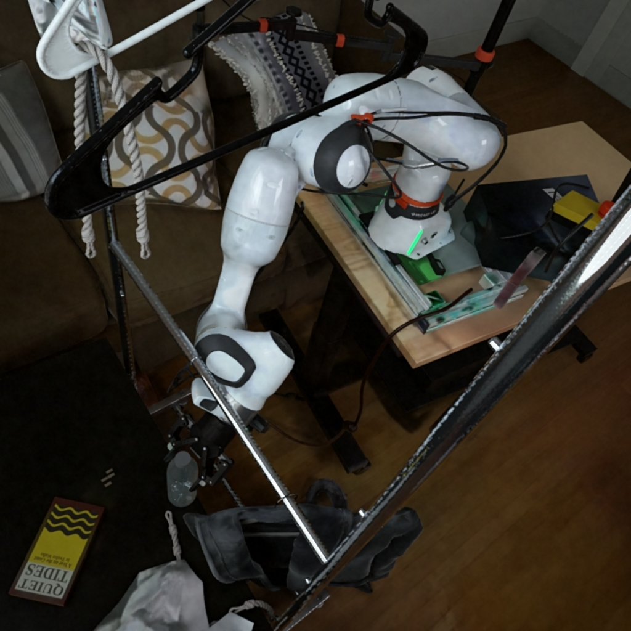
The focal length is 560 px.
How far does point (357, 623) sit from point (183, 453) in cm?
84.2

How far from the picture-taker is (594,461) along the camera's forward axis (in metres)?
2.013

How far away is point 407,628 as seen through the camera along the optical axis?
156.4cm

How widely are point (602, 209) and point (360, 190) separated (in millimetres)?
591

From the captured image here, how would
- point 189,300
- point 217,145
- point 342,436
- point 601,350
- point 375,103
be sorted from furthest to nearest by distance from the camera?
point 601,350
point 217,145
point 342,436
point 189,300
point 375,103

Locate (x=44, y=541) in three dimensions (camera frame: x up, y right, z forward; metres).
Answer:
(-0.441, -0.529, 1.093)

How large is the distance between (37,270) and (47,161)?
35.6 cm

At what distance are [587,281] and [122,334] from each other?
1170 mm

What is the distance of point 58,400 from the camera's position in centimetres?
128.9

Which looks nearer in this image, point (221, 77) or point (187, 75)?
point (187, 75)

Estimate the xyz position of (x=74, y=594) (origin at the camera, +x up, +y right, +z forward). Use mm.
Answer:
(-531, -459, 1068)

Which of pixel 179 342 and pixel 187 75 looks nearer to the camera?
pixel 187 75

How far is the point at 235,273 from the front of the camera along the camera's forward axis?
1.042 meters

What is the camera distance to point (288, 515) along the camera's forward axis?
929mm

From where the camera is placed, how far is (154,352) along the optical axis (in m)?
1.810

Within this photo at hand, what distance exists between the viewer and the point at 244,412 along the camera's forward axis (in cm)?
103.5

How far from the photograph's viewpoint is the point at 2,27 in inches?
61.83
